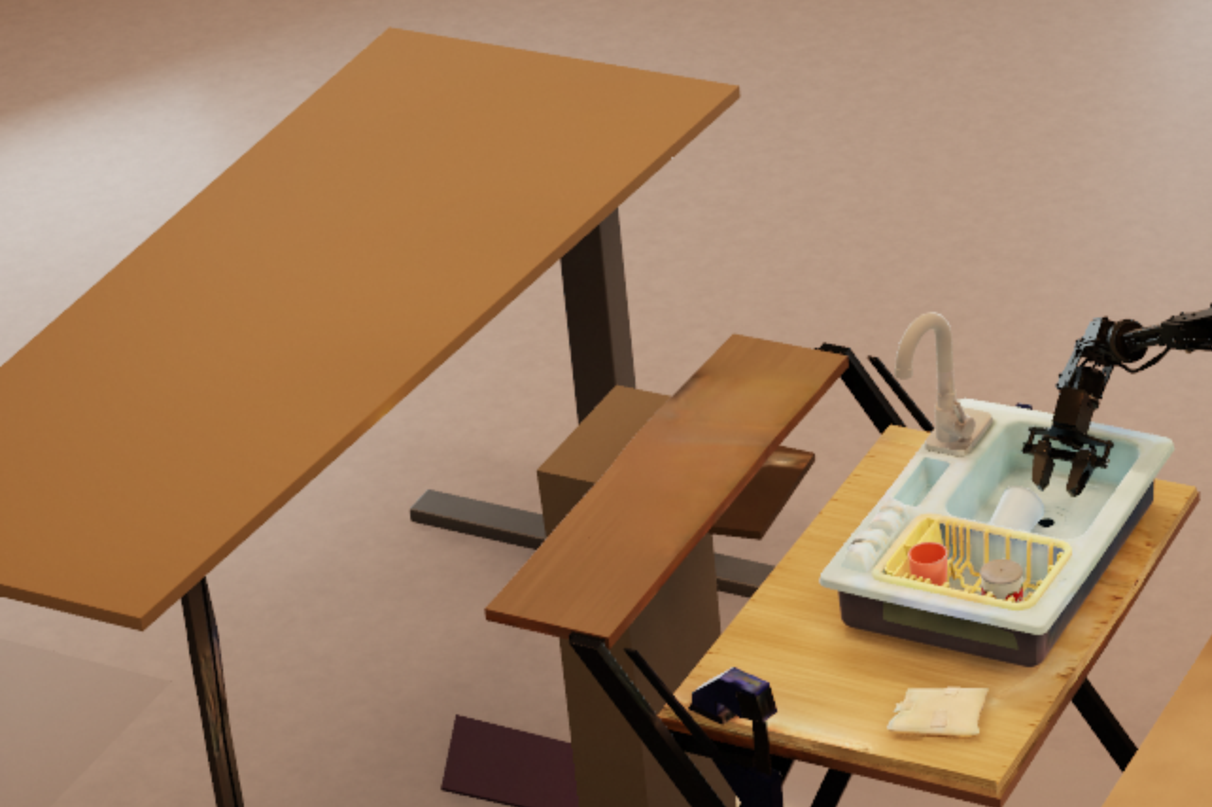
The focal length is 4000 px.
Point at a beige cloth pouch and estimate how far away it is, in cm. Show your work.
Position in the image: (946, 719)
Opposite edges: (898, 713), (981, 713)
Span in the image = 981 - 898 = 83 px
Real span ≈ 8.7 cm
Distance = focal length * real span / span in the image = 4000 * 8.7 / 83 = 419.3 cm
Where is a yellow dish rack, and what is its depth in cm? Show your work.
Position in the image: (908, 537)
Opposite edges: (892, 545), (1055, 578)
Span in the image = sqrt((1055 - 892)^2 + (578 - 545)^2) = 166 px
Real span ≈ 18.8 cm
Distance = focal length * real span / span in the image = 4000 * 18.8 / 166 = 453.0 cm
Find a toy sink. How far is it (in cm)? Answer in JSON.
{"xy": [993, 441], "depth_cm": 452.2}
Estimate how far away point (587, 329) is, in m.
5.62
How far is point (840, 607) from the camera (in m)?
4.37
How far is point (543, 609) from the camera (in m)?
4.32
